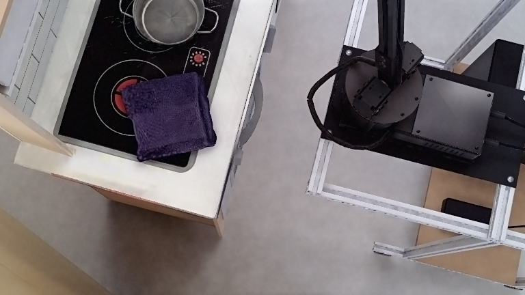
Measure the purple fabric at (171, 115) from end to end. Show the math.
Actual size ≈ 10.6 cm
Opposite edges: (132, 124), (209, 107)
Size in pixels = √((209 − 132)² + (124 − 107)²) = 79 px
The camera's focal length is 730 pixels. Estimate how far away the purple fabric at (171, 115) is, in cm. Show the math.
Distance = focal length × actual size ÷ size in pixels = 730 × 10.6 ÷ 79 = 97.9 cm
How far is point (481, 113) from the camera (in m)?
0.96
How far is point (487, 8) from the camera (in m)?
1.78
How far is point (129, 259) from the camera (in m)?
1.64
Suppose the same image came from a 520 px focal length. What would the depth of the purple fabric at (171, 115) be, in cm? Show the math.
Distance = focal length × actual size ÷ size in pixels = 520 × 10.6 ÷ 79 = 69.8 cm
